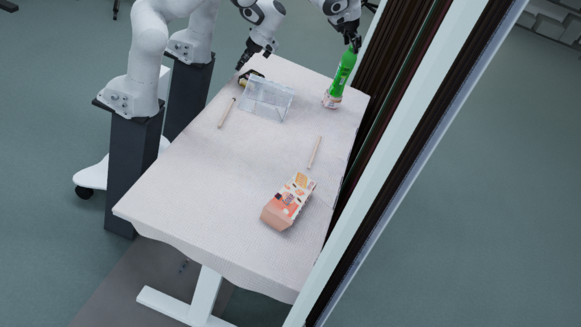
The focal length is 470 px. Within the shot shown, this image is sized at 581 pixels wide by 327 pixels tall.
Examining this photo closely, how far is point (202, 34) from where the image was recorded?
6.726ft

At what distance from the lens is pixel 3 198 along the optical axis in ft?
6.916

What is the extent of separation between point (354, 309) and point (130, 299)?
0.997 metres

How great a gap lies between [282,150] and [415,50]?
61.5cm

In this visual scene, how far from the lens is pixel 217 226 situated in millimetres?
1459

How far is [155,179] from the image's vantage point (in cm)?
153.2

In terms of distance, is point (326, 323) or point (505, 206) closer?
point (326, 323)

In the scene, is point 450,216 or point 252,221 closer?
point 252,221

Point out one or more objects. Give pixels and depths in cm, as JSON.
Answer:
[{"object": "translucent stand", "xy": [263, 104], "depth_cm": 196.2}, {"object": "green bottle", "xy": [349, 58], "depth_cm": 202.3}]

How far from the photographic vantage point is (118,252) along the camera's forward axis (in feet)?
6.797

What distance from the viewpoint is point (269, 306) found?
6.863ft

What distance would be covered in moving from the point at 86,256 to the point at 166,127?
71.8 cm

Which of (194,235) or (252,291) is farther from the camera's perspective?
(252,291)

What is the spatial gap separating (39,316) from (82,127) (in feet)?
3.753

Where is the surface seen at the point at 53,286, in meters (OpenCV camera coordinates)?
(-0.936, 0.484, 1.871)

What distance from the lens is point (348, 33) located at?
1934mm

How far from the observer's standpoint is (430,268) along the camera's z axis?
2.566 metres

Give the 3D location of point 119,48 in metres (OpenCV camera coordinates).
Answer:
(-1.185, -0.796, 3.289)
